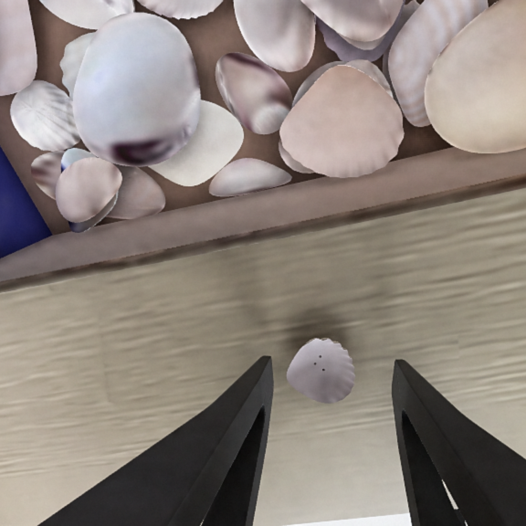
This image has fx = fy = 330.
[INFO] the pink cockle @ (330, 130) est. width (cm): 2.3
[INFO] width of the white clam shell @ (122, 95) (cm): 2.8
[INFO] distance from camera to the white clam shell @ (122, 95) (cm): 7.3
